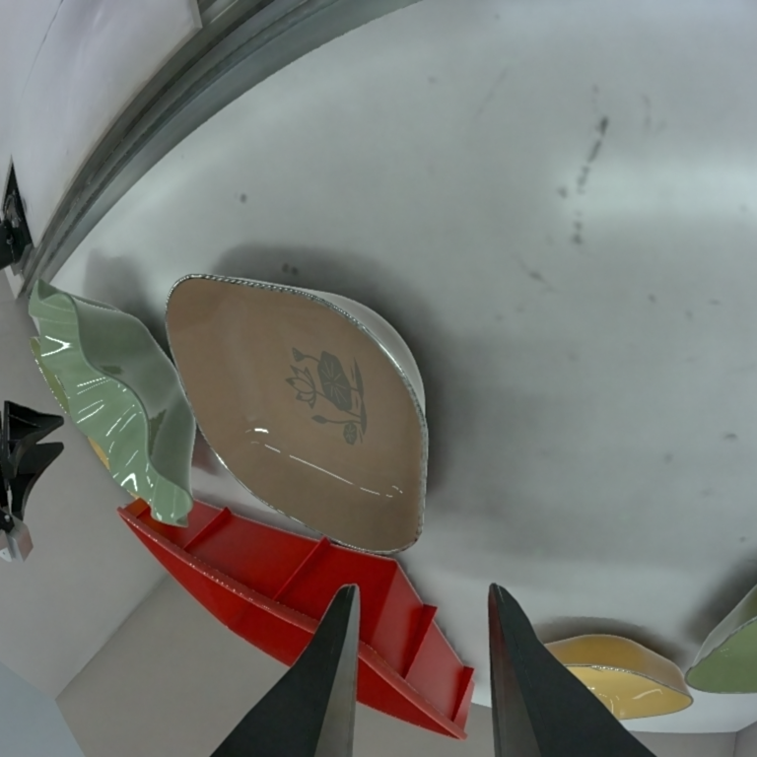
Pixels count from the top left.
### how far ahead along the gripper direction is the green scalloped bowl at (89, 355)
Measure in centimetres. Roughly is fine.
around 9 cm

### Looking at the image, is the spot at (591, 215) situated on the gripper's left or right?
right

### Which direction and how far sideways to align the fingertips with the green scalloped bowl in centimetres? Roughly is fine.
left: 19 cm

